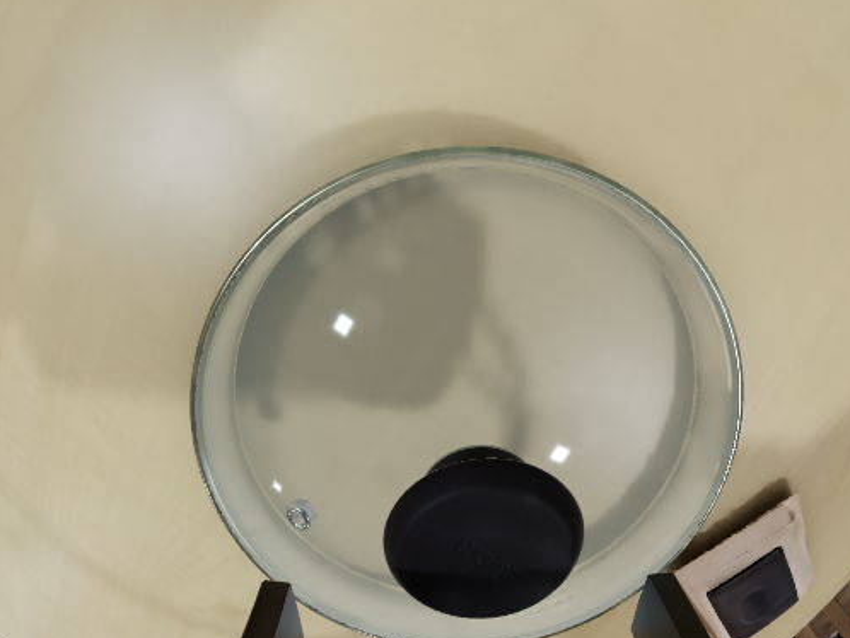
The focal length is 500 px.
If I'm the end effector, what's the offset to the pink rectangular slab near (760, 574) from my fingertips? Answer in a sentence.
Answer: My fingers reach the pink rectangular slab near (760, 574) once I move 6.6 inches right, 3.2 inches down and 2.7 inches forward.
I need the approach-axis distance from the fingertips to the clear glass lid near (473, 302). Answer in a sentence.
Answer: The axial distance from the jaws to the clear glass lid near (473, 302) is 1.3 inches.
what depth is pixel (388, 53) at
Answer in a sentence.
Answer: The distance from the camera to pixel (388, 53) is 5.9 inches.
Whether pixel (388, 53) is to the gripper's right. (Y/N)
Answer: N
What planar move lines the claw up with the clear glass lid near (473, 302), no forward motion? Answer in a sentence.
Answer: The horizontal and vertical correction to target the clear glass lid near (473, 302) is 0.0 inches right and 2.6 inches up.
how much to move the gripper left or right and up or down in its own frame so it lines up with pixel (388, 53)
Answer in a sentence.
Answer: The sideways and vertical offset from the gripper's axis to pixel (388, 53) is 1.0 inches left and 5.9 inches up.
